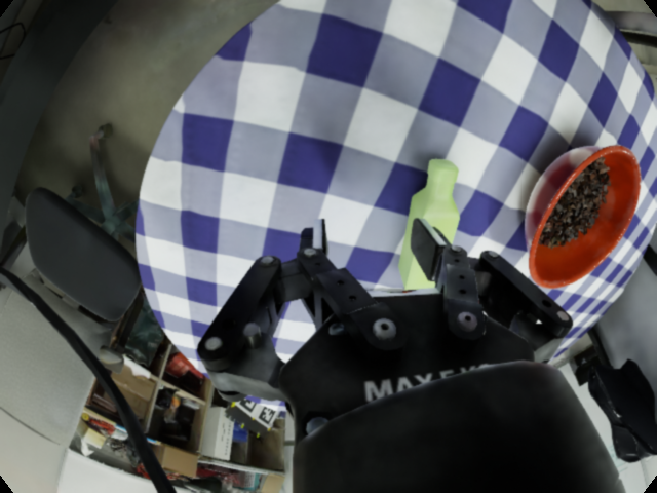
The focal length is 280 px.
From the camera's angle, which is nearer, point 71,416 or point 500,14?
point 500,14

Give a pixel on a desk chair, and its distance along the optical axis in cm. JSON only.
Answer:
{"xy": [111, 278], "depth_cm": 63.2}

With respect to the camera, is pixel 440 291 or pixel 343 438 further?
pixel 440 291

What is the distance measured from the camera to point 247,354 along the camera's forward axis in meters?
0.079

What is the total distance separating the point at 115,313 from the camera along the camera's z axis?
0.750m

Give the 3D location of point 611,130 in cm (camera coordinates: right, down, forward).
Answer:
(29.9, -12.2, 16.1)

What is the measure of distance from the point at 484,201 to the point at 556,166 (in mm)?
77

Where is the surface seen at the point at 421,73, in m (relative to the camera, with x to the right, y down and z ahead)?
(0.064, -0.119, 0.156)

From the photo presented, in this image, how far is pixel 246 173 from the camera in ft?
0.664

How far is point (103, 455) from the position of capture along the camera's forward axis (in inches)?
32.80

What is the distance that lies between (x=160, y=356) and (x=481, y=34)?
1705 mm

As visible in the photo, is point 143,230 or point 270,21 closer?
point 270,21

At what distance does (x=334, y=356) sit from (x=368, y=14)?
7.44 inches

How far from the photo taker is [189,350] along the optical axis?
0.382 meters

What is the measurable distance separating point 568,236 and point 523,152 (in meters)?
0.126

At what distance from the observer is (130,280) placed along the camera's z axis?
0.649 m

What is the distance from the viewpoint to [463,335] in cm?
6.9

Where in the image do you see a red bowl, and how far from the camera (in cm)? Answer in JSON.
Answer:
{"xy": [609, 224], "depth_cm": 19.4}

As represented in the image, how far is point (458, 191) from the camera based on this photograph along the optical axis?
0.710 feet
